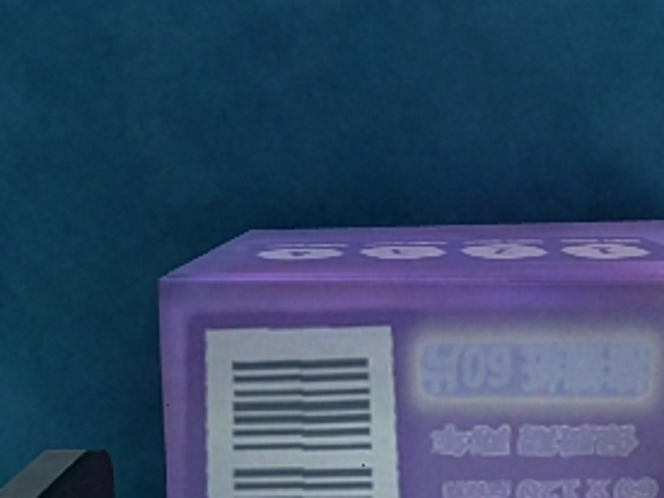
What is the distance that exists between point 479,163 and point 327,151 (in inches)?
0.98

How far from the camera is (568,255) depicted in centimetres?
13.4

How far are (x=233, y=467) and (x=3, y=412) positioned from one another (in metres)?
0.068

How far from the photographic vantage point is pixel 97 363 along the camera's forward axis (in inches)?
7.12

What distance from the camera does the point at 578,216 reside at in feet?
0.534

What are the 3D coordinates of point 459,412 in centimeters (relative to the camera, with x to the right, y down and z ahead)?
(1.6, 2.0, 12.6)

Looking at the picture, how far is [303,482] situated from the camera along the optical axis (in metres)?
0.130

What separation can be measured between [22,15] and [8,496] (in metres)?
0.084

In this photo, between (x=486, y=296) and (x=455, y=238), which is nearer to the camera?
(x=486, y=296)

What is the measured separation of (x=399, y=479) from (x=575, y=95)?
0.225 feet

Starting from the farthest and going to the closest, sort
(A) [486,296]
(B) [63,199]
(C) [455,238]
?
(B) [63,199] > (C) [455,238] > (A) [486,296]

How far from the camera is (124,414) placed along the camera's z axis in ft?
0.596

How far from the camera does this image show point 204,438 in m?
0.132

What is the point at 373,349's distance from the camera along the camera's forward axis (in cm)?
12.6

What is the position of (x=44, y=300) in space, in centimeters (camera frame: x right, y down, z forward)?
(-4.7, 0.8, 18.0)

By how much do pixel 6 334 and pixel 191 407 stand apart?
6.3 cm

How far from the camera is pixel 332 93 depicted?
0.166 m

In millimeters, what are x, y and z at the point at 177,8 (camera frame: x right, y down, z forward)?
(-24, -39, 168)

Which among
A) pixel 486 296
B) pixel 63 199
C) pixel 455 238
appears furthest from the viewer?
pixel 63 199

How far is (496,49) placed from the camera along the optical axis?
0.526 ft
